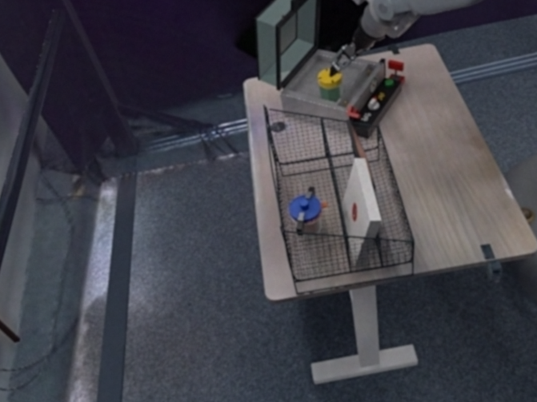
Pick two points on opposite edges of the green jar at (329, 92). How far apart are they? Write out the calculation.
Actual size ≈ 6.1 cm
Endpoints: (320, 94), (343, 90)
Size in pixels = sqrt((343 - 320)^2 + (94 - 90)^2) = 23 px
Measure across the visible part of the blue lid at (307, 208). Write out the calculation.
Actual size ≈ 7.1 cm
Endpoints: (288, 208), (321, 208)
Size in pixels = 321 - 288 = 33 px
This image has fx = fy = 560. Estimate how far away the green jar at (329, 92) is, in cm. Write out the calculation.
Distance from the camera = focal length * actual size / size in pixels = 560 * 6.1 / 23 = 148.5 cm
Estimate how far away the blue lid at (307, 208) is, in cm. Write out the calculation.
Distance from the camera = focal length * actual size / size in pixels = 560 * 7.1 / 33 = 120.5 cm
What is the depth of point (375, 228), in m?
1.082
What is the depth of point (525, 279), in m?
1.741
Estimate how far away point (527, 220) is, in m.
1.703
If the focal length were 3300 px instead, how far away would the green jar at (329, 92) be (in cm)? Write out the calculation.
Distance from the camera = focal length * actual size / size in pixels = 3300 * 6.1 / 23 = 875.2 cm
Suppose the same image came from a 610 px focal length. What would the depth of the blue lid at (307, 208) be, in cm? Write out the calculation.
Distance from the camera = focal length * actual size / size in pixels = 610 * 7.1 / 33 = 131.2 cm
